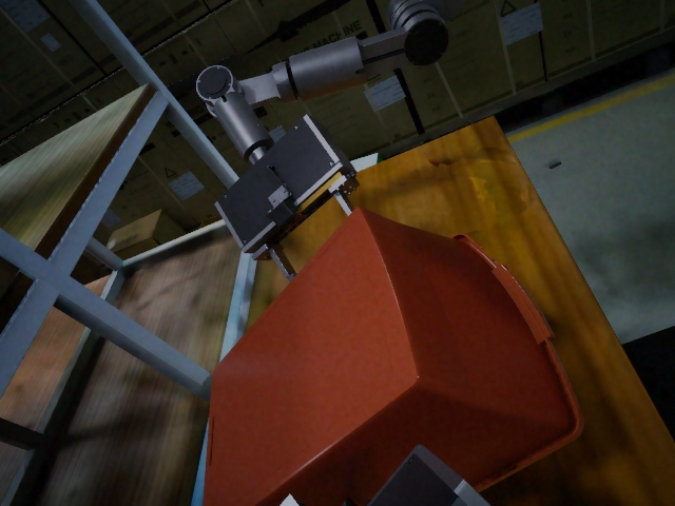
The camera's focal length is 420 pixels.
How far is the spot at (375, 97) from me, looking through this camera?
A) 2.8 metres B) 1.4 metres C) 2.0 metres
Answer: C) 2.0 metres
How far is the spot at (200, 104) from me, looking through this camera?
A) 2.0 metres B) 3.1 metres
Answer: A) 2.0 metres
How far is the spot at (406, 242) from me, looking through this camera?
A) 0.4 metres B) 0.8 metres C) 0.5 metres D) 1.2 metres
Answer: A) 0.4 metres
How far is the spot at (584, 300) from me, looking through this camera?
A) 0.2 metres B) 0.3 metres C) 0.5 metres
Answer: C) 0.5 metres
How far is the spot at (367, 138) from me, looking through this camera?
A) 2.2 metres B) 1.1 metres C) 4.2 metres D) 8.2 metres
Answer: A) 2.2 metres
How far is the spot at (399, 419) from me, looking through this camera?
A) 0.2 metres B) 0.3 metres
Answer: B) 0.3 metres
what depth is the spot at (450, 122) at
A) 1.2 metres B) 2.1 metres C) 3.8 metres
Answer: B) 2.1 metres
